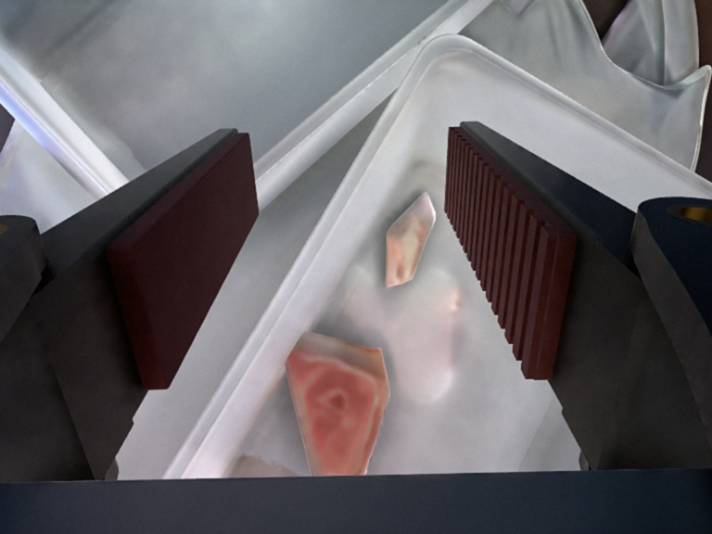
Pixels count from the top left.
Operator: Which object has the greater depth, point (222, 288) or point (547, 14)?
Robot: point (547, 14)
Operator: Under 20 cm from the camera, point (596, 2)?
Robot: no
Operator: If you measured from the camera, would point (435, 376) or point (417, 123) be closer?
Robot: point (417, 123)
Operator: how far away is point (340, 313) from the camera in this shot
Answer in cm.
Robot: 32.9
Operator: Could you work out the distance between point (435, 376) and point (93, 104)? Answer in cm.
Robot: 28.9
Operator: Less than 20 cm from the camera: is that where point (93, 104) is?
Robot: no
